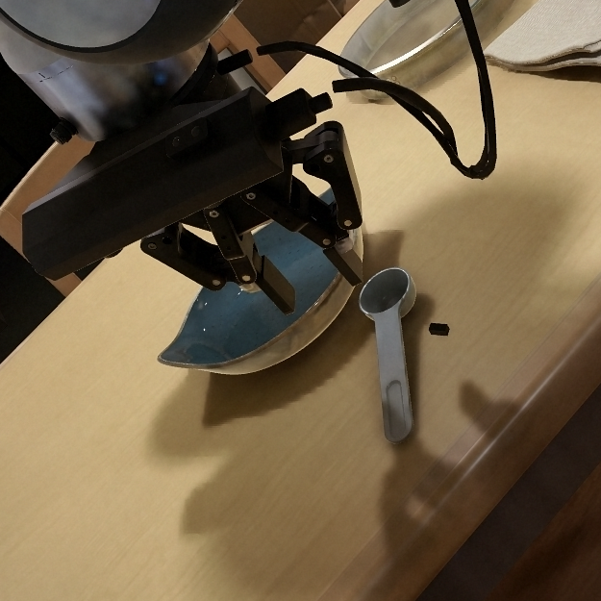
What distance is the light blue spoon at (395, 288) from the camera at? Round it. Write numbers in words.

Sixty-four centimetres

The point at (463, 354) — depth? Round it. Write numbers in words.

Fifty-six centimetres

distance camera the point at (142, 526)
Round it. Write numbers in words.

Sixty-five centimetres

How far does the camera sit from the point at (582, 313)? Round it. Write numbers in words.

Fifty-one centimetres

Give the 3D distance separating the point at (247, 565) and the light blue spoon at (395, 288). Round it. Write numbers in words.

Twenty-two centimetres

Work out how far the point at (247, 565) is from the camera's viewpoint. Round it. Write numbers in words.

Fifty-five centimetres

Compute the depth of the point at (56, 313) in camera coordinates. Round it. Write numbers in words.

One hundred eleven centimetres

